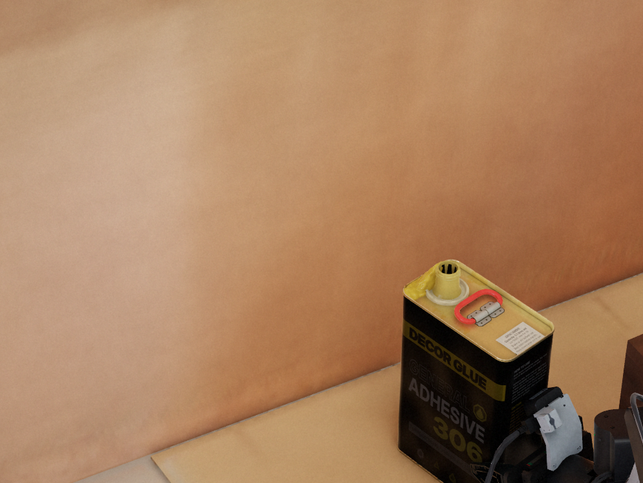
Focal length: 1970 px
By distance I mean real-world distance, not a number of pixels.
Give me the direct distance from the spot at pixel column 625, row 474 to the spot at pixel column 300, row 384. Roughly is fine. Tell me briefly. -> Straight line: 0.5 m.
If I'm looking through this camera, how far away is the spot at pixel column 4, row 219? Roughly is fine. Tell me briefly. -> Roughly 2.0 m from the viewpoint.
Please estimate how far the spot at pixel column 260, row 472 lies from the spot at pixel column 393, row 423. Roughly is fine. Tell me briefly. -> Around 0.2 m.
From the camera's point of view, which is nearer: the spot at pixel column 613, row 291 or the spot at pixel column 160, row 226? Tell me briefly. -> It's the spot at pixel column 160, row 226.
